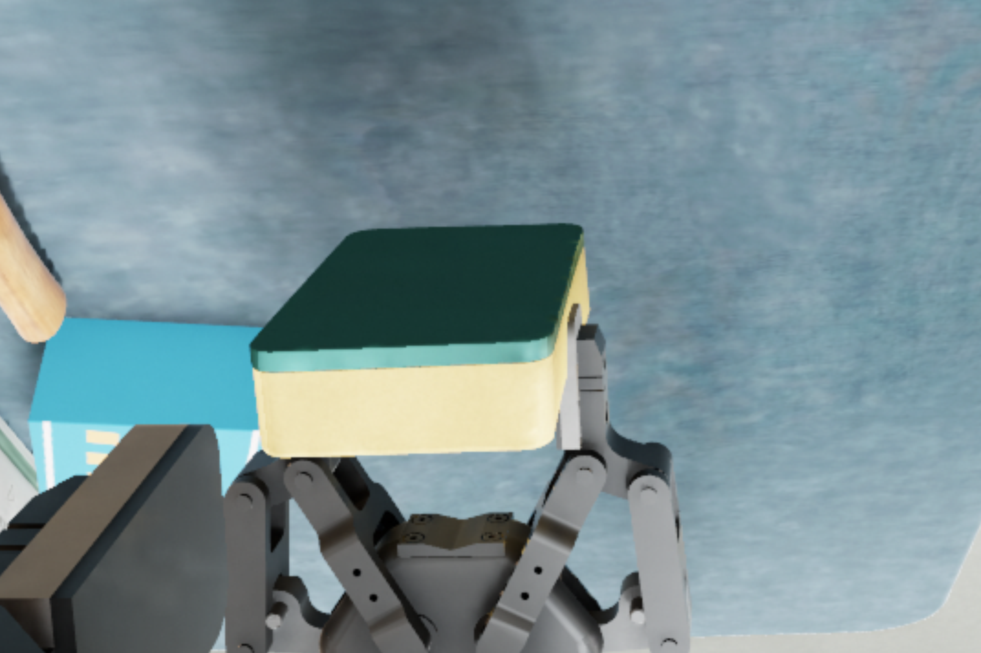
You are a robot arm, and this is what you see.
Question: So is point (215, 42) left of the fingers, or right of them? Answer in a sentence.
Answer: To grasp point (215, 42), the jaws have to slide left.

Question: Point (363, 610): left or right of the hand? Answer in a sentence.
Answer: With the gripper as reference, point (363, 610) sits to the left.

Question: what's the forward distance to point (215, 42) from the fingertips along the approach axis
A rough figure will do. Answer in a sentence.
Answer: The forward offset of point (215, 42) from the gripper's fingertips along the approach axis is 0.38 m.

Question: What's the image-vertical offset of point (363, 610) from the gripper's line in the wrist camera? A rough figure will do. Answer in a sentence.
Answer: Viewed through the wrist-mounted camera, point (363, 610) is displaced vertically from the gripper's boresight by 0.15 m down.

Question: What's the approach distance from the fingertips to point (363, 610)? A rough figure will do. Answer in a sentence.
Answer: In the pointing direction, the distance still to close between the jaws and point (363, 610) is 0.25 m.

